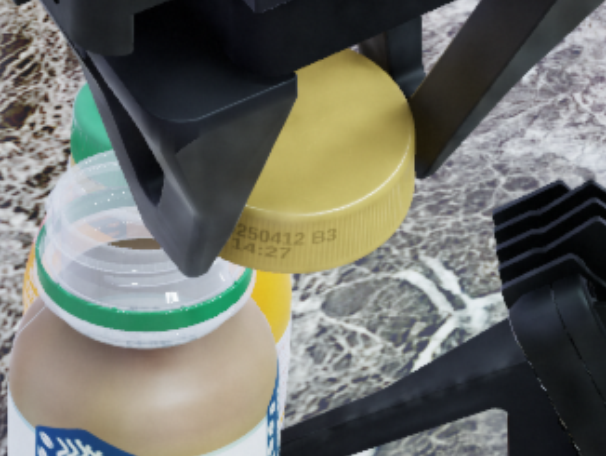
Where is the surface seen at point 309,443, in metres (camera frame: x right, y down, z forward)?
(0.001, 0.047, 0.623)

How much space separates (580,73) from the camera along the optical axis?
0.883 meters

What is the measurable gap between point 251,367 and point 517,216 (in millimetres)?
58

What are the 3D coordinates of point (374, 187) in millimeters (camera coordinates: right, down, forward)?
(11, -6, 429)

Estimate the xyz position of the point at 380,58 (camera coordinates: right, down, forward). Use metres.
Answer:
(0.012, -0.026, 0.445)

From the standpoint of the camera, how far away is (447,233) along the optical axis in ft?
2.663

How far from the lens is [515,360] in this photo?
0.611 m

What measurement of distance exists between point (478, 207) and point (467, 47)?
1.330 feet

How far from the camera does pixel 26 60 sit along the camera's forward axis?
0.877 m

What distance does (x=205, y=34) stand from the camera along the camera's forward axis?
37.0cm

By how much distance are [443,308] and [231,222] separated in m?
0.373

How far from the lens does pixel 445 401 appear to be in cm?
61.6

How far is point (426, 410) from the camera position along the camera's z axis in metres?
0.617

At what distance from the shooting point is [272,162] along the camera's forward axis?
43.0 cm

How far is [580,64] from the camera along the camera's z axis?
0.888 metres

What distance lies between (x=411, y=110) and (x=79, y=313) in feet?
0.343
